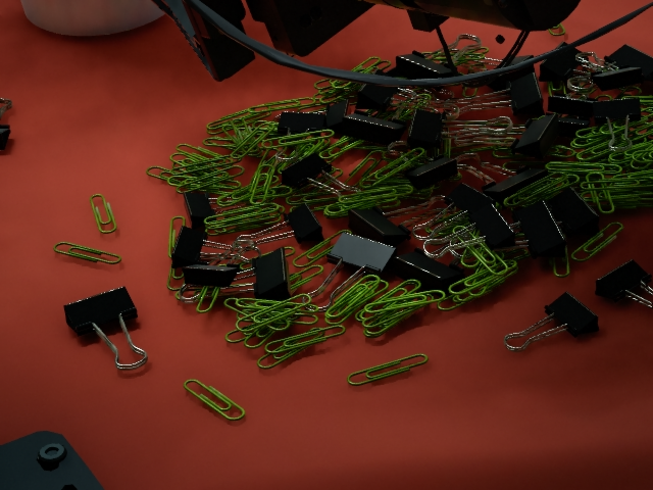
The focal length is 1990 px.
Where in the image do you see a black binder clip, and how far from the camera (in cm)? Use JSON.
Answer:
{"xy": [529, 86], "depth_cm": 86.6}

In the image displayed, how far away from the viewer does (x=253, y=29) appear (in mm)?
952

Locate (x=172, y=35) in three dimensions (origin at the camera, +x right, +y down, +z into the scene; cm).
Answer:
(-7.4, -10.1, 95.3)

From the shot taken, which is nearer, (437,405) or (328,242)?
(437,405)

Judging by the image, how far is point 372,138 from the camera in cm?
84.1

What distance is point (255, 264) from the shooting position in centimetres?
76.3

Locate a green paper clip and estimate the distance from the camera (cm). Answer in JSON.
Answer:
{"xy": [277, 306], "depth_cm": 73.6}

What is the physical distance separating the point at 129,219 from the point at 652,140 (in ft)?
0.717

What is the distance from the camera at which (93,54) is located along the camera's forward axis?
3.092ft

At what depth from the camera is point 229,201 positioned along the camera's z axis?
31.82 inches

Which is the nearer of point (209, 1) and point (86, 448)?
point (86, 448)

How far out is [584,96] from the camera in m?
0.861

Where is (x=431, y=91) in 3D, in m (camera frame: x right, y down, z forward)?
(0.047, -0.069, 0.886)

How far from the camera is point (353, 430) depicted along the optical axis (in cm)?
68.1

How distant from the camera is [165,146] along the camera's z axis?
0.864 m

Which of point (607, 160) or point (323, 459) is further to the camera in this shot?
point (607, 160)

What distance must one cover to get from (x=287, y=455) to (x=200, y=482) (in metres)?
0.031

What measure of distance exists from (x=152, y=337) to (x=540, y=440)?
16.2cm

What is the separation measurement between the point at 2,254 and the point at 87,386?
4.02 inches
